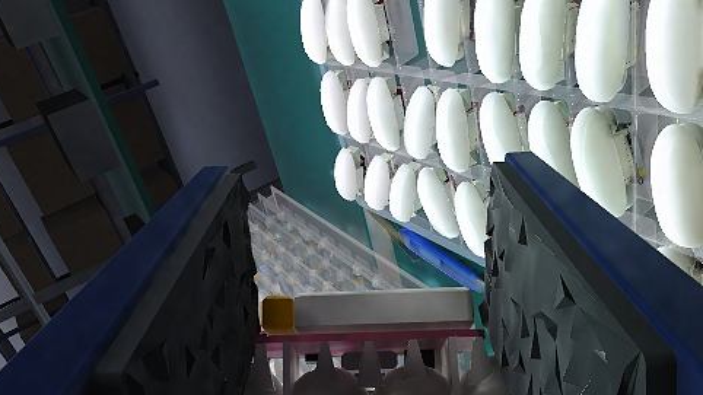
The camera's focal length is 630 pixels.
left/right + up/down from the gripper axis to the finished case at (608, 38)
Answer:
Right: 11.7 centimeters and up: 1.2 centimeters
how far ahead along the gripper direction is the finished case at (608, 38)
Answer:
23.5 centimeters
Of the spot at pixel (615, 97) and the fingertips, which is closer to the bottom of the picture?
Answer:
The fingertips
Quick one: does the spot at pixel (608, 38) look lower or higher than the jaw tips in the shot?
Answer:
Higher
